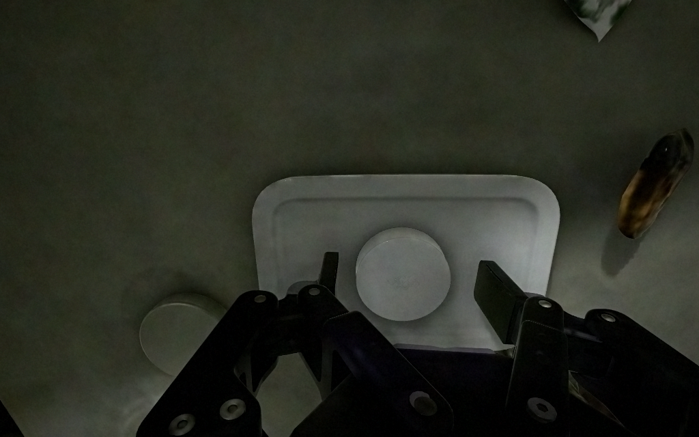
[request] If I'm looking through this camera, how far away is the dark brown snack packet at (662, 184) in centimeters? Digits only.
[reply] 14.9
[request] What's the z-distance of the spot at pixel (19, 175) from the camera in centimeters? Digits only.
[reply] 20.2
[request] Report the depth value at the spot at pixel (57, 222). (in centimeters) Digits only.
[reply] 21.1
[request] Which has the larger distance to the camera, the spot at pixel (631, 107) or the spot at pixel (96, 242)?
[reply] spot at pixel (96, 242)
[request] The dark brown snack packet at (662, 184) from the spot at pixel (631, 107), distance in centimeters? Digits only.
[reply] 5.6
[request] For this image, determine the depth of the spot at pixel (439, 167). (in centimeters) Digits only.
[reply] 19.2
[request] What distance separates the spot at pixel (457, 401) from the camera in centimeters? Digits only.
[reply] 7.7
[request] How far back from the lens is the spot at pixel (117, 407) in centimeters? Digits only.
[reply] 25.9
